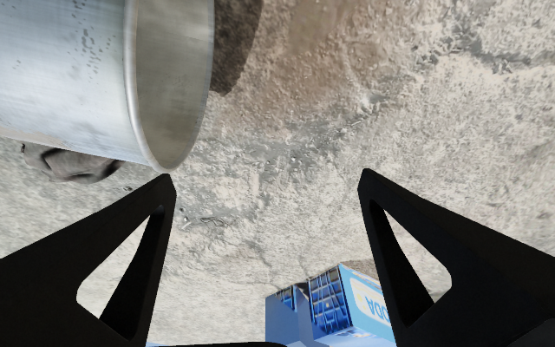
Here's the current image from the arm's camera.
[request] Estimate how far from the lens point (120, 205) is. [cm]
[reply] 8 centimetres
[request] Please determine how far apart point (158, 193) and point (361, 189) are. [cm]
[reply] 9 centimetres
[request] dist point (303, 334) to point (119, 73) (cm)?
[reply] 90 centimetres
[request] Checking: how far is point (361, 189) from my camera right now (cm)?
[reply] 12 centimetres
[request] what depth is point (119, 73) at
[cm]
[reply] 17 centimetres
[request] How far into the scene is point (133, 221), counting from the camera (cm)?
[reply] 8 centimetres
